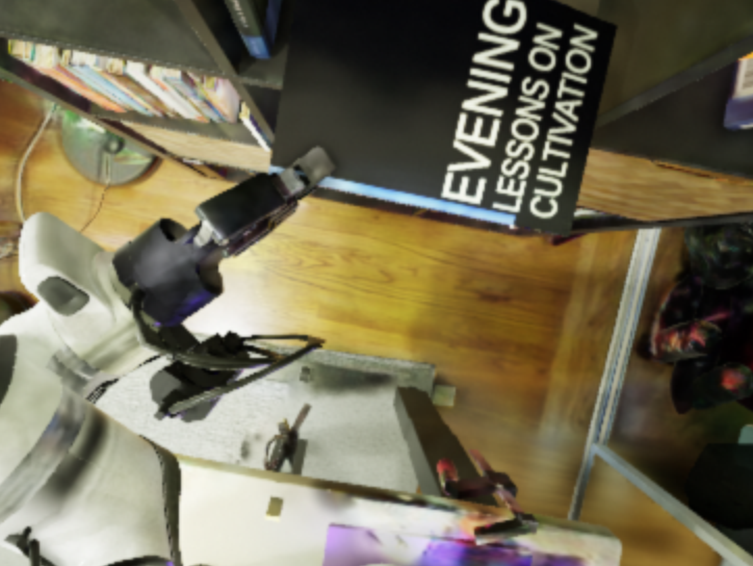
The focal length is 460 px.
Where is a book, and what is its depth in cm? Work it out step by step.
Pixel: (410, 130)
Edges: (287, 59), (594, 124)
Size in pixels = √((594 - 287)² + (124 - 59)²) = 314 px
Real size ≈ 23.4 cm
Distance = focal length · real size / size in pixels = 460 · 23.4 / 314 = 34.3 cm
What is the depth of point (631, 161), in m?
0.523
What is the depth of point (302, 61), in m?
0.333
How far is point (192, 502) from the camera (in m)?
0.654
